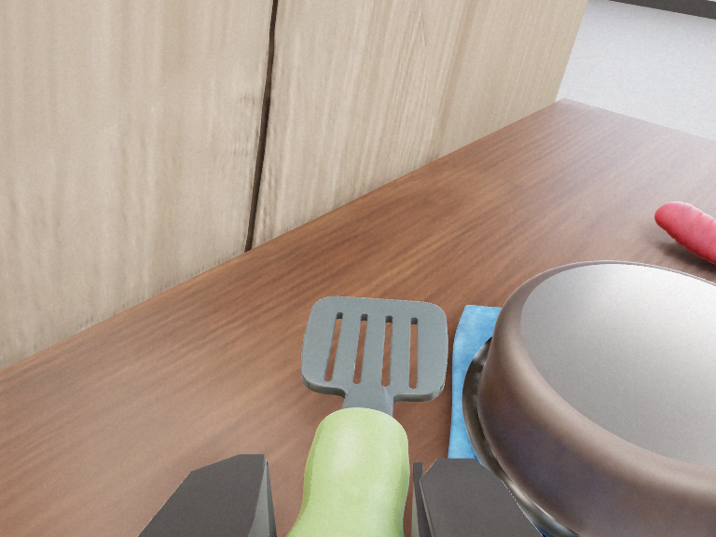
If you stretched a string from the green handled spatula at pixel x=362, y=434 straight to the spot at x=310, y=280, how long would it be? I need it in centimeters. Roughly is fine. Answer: 14 centimeters
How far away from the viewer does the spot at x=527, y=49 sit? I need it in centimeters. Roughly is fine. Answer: 35 centimeters
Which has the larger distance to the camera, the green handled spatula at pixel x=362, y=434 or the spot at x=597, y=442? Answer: The spot at x=597, y=442
